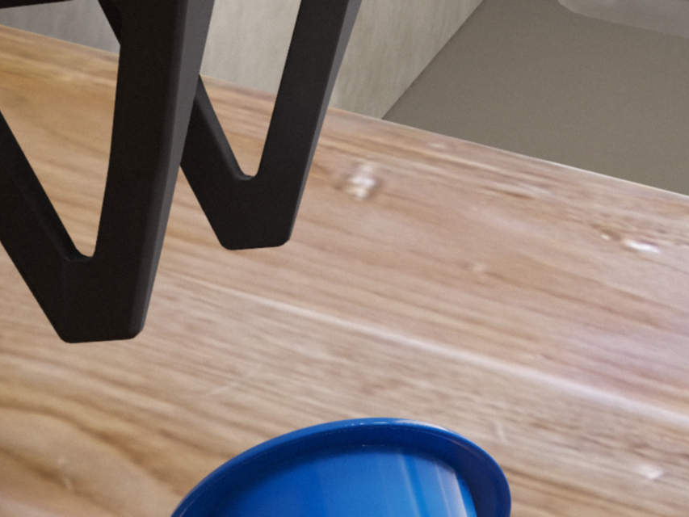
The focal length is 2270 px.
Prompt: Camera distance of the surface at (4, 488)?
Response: 551 mm

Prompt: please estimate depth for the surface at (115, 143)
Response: 378 mm

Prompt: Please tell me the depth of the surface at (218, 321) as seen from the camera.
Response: 617 mm

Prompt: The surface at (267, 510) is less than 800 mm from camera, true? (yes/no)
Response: yes

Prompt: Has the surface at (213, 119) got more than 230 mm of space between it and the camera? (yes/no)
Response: yes

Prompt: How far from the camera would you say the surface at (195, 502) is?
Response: 465 mm

